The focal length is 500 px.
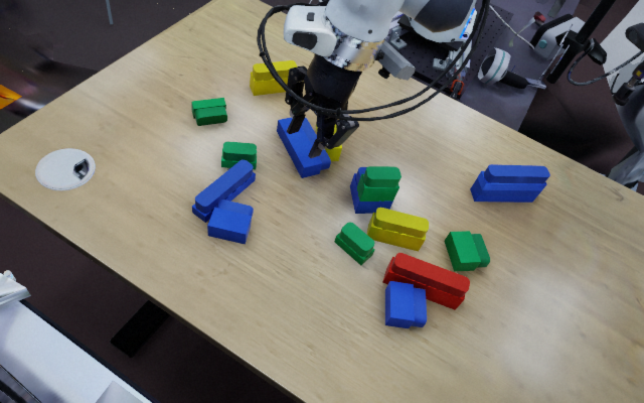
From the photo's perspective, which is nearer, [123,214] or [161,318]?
[123,214]

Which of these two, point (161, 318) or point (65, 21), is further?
point (65, 21)

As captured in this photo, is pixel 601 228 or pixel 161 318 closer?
pixel 601 228

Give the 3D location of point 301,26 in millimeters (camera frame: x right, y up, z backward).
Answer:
(-26, 222, -636)

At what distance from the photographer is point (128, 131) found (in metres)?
0.938

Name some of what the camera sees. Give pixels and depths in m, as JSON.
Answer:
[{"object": "red block", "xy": [439, 280], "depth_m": 0.785}, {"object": "green block", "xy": [372, 187], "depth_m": 0.853}, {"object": "yellow block", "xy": [413, 227], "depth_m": 0.839}, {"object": "blue building block", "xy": [514, 198], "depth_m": 0.982}]

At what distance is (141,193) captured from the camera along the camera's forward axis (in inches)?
33.87

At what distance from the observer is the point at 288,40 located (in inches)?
25.39

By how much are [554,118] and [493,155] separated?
5.136ft

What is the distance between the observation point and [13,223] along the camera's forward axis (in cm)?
161.4

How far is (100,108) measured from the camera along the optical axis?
3.153ft

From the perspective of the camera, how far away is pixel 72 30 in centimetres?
221.0

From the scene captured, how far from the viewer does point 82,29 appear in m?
2.223

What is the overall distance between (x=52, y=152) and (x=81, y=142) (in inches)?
1.96

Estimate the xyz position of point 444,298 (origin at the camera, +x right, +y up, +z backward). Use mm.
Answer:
(198, -157, -810)

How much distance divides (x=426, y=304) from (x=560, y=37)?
35.53 inches

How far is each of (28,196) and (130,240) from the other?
18.7 cm

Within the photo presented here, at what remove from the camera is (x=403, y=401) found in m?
0.722
